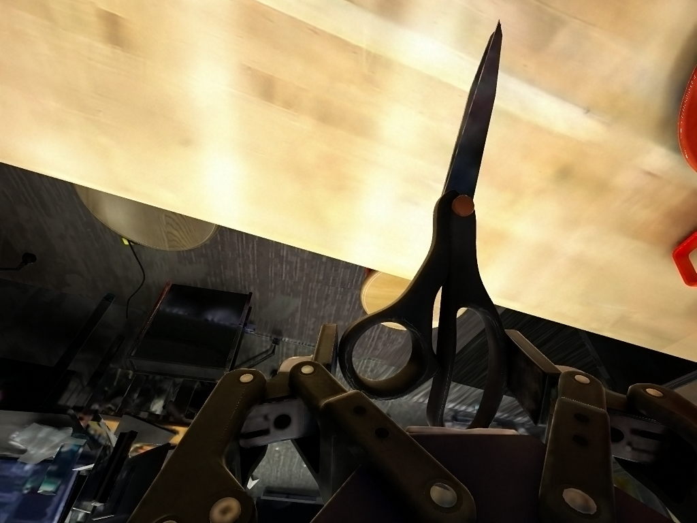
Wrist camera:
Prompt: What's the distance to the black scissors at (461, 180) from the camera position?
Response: about 154 mm

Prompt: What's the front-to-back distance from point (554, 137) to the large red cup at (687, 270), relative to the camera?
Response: about 82 mm

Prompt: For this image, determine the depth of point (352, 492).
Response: about 71 mm

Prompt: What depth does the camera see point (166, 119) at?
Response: about 360 mm

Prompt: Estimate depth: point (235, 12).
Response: about 294 mm

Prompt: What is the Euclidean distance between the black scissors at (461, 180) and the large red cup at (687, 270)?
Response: about 485 mm

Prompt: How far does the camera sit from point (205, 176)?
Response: about 406 mm

